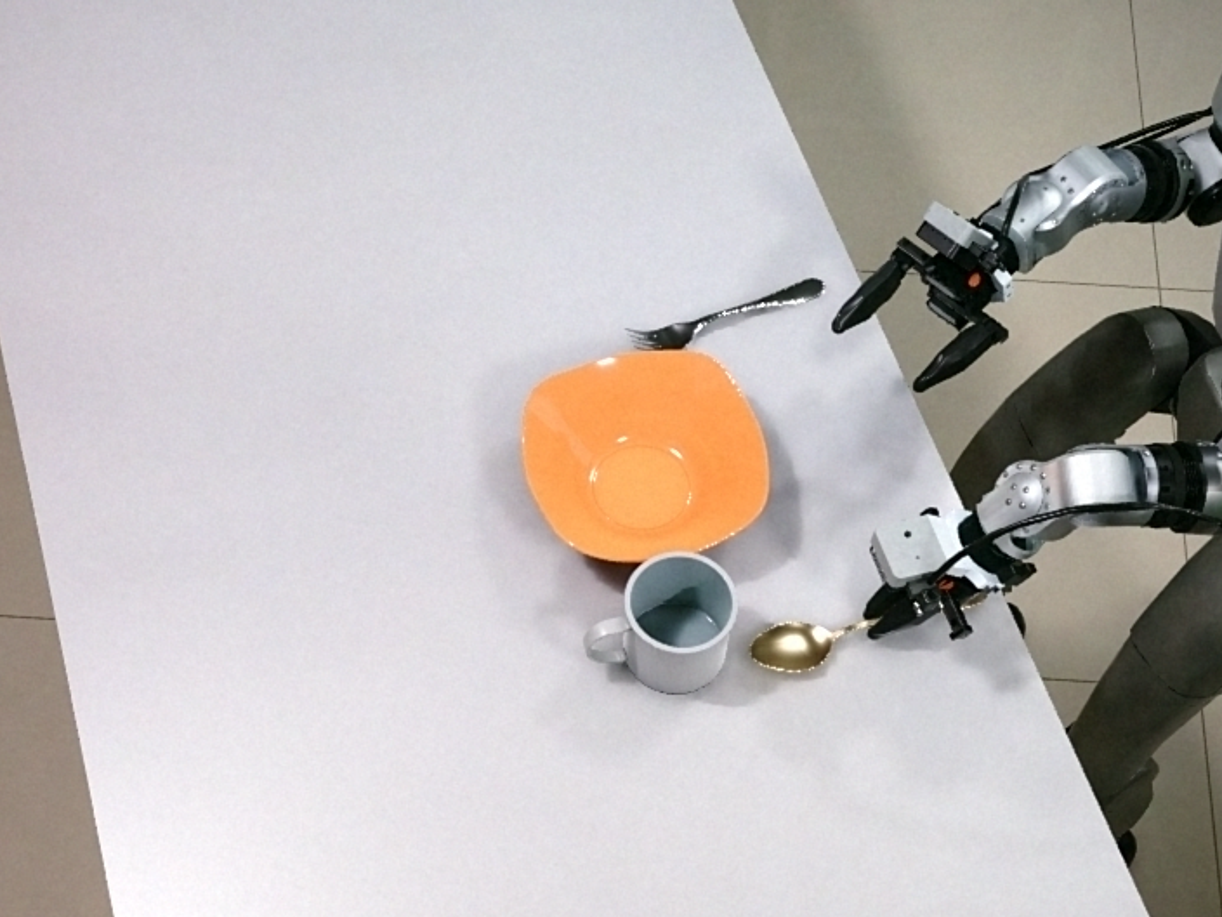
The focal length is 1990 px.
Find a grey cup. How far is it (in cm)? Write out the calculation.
Location: (658, 627)
Edges: (639, 680), (698, 554)
Apparent span = sqrt((698 - 639)**2 + (680 - 554)**2) = 139 px
True span ~ 11.2 cm
Depth = focal length * true span / apparent span = 1990 * 11.2 / 139 = 160.3 cm
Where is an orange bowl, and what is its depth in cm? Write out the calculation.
Location: (597, 445)
Edges: (526, 476), (761, 435)
Apparent span = sqrt((761 - 526)**2 + (476 - 435)**2) = 239 px
True span ~ 19.5 cm
Depth = focal length * true span / apparent span = 1990 * 19.5 / 239 = 162.4 cm
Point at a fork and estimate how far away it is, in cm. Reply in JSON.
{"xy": [802, 290], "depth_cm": 175.2}
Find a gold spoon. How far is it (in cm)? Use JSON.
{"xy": [773, 652], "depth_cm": 157.3}
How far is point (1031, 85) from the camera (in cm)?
285.5
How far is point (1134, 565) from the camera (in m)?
2.486
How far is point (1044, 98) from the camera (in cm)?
284.5
